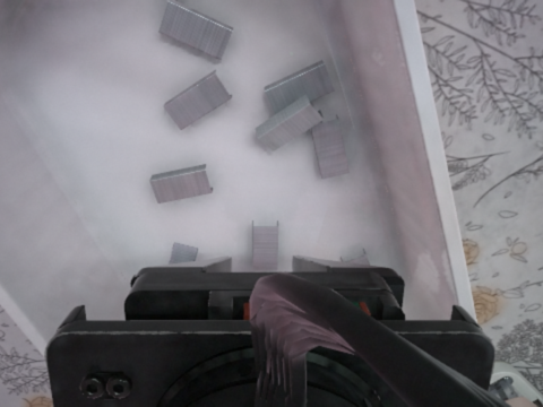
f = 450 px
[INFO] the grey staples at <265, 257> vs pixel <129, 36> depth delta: 0.046 m
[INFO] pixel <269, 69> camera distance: 0.189 m
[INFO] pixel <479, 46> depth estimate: 0.191 m
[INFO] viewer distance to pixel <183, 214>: 0.221 m
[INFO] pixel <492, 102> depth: 0.203 m
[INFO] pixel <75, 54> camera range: 0.184 m
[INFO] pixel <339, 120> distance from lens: 0.201 m
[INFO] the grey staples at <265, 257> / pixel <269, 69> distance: 0.092 m
